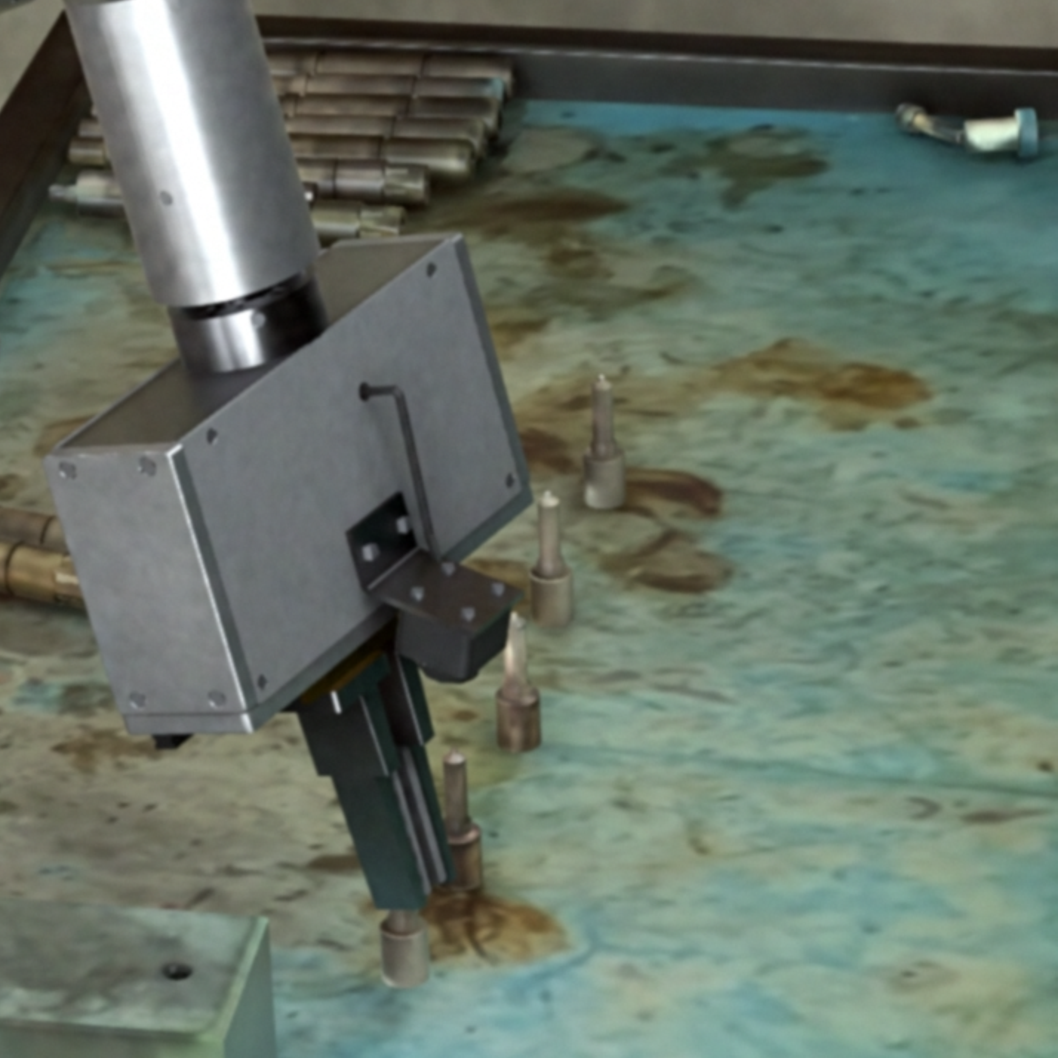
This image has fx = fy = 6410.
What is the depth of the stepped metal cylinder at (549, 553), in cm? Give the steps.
Real size: about 4.5 cm
Edge pixels: (547, 492), (552, 628)
Size in pixels = sqrt((552 - 547)^2 + (628 - 492)^2) = 136 px
Depth = focal length * real size / size in pixels = 6410 * 4.5 / 136 = 212.1 cm
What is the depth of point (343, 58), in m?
2.375
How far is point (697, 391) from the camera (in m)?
2.162
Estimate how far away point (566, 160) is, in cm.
232.7
